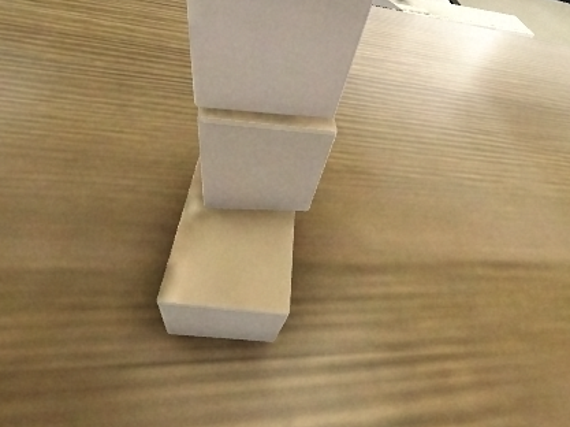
gripper aperture needed for the wooden cube at (237, 152), in millimetres? Answer in a sentence.

The wooden cube at (237, 152) has a width of 28 mm.

How far would I have to move to get from the wooden cube at (237, 152) to the wooden base block at (209, 257) in a straight line, in millimetres? Answer in a sentence.

The segment joining the wooden cube at (237, 152) and the wooden base block at (209, 257) has a length of 26 mm.

How far away from the viewer does the wooden base block at (209, 257) sit, in millimetres? Answer in a sentence.

The range from the camera to the wooden base block at (209, 257) is 78 mm.

Give me the depth of the wooden cube at (237, 152). In millimetres, please. Answer in a sentence.

The wooden cube at (237, 152) has a depth from the camera of 70 mm.

